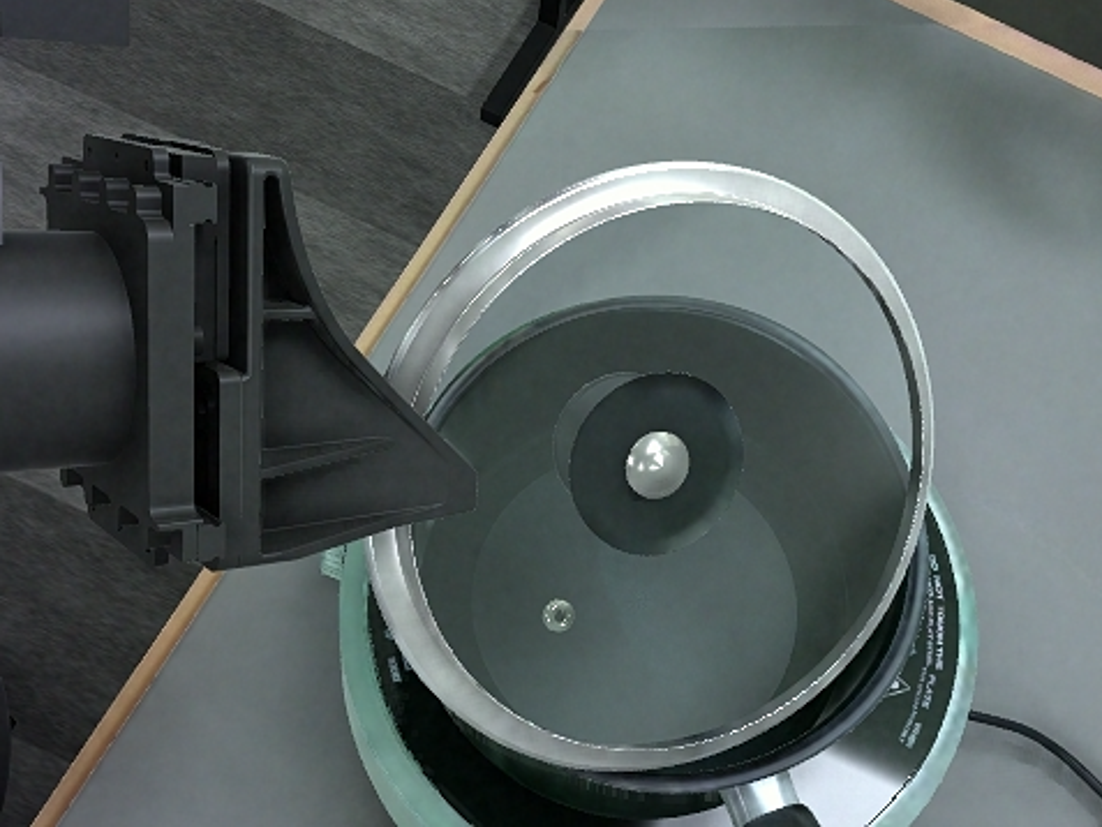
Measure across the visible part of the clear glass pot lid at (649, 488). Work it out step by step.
Real span ≈ 19.3 cm
Edge pixels: (614, 771), (691, 162)
Span in the image = √((691 - 614)² + (771 - 162)²) = 614 px
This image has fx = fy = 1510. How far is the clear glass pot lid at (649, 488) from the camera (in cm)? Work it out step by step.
Distance from the camera = focal length · real span / span in the image = 1510 · 19.3 / 614 = 47.5 cm
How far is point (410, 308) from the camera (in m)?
0.736
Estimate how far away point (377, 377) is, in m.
0.396
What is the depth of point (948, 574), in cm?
64.0
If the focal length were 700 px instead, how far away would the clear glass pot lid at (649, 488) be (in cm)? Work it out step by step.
Distance from the camera = focal length · real span / span in the image = 700 · 19.3 / 614 = 22.0 cm
